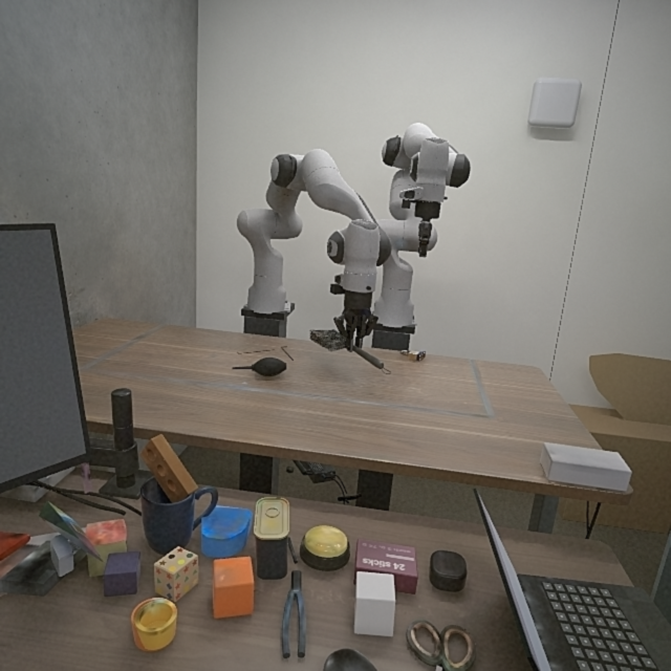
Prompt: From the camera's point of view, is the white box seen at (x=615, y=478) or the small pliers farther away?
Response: The white box

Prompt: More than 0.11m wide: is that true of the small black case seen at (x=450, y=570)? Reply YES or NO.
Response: NO

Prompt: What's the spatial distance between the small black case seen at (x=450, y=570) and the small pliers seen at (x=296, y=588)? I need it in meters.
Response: 0.239m

